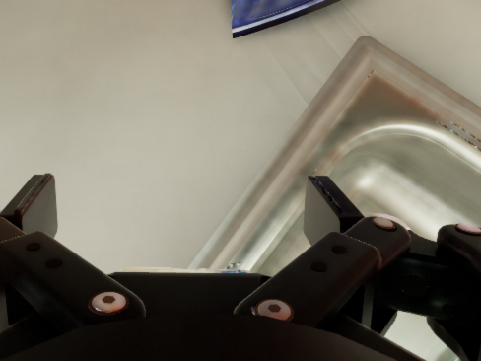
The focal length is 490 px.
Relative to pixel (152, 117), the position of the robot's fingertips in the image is lower.
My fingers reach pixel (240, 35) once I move 1.7 in to the right, 1.8 in up and 6.8 in forward.
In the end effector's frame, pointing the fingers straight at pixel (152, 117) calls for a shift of 0.7 in to the left and 0.4 in down.
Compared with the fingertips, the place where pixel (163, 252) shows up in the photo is lower.
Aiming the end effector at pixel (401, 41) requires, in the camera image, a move up.
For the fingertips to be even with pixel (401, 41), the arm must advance 6.1 in.
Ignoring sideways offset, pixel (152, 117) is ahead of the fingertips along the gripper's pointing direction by 6.5 in.
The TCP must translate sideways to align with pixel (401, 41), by 5.7 in to the right.
